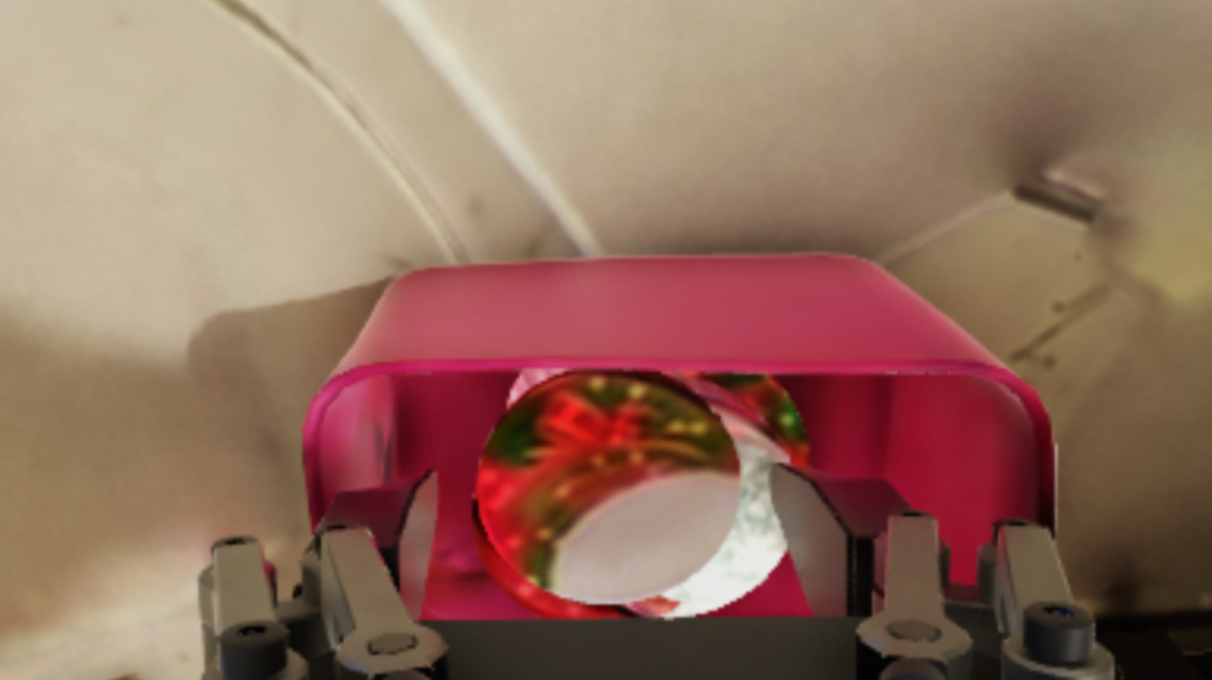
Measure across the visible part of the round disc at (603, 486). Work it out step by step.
Actual span ≈ 5.3 cm
Endpoints: (478, 486), (742, 486)
Apparent span = 742 - 478 = 264 px
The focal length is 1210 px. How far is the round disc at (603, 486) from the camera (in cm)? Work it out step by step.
Depth = focal length · actual span / apparent span = 1210 · 5.3 / 264 = 24.3 cm
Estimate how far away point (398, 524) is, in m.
0.179
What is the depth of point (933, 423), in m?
0.241
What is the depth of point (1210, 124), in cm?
25.3
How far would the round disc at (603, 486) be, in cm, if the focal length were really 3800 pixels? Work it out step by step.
Depth = focal length · actual span / apparent span = 3800 · 5.3 / 264 = 76.3 cm
